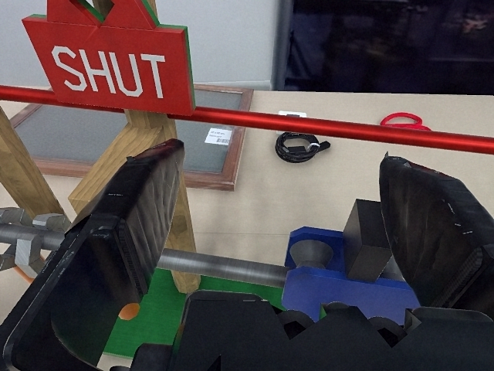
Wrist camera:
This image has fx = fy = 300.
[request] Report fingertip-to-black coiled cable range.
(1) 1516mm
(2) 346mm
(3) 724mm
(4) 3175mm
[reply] 2
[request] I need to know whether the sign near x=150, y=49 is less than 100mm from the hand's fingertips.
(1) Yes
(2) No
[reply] 1
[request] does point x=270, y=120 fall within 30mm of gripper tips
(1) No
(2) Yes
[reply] 1
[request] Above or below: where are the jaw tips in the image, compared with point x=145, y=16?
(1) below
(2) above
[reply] 1
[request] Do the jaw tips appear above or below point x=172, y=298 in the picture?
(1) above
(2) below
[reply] 1
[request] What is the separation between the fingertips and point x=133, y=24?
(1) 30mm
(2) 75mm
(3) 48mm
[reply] 2
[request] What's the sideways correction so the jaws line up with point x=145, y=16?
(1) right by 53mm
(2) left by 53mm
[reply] 2
